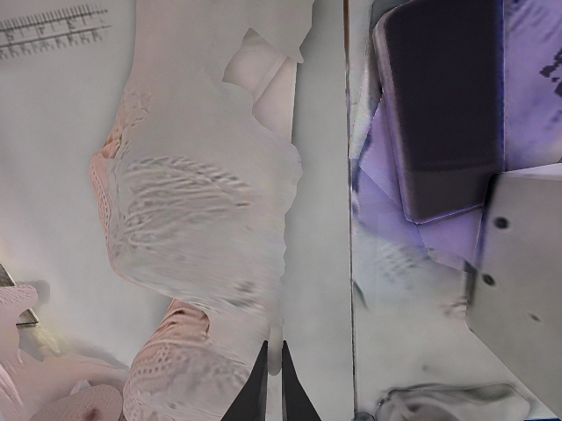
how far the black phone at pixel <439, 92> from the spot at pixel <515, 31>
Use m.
About 0.060m, straight-line.
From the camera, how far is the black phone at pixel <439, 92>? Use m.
Maybe 0.123m.
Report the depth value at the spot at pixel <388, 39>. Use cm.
About 11.6cm from the camera.
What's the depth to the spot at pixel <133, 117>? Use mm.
Looks like 118mm.
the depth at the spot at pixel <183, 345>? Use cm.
About 13.9cm.
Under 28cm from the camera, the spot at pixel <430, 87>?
Yes.
